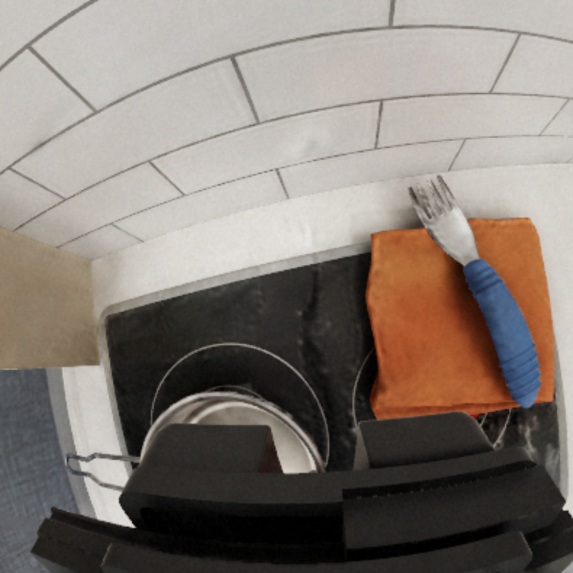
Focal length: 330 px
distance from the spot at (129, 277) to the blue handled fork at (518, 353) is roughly 22.9 cm
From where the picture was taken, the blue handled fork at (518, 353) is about 12.9 cm away.
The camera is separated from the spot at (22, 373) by 23.2 cm.
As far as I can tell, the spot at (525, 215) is 16.6 cm from the camera.
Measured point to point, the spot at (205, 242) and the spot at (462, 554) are 19.4 cm apart.
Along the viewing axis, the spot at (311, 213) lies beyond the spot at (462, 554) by 16.6 cm.
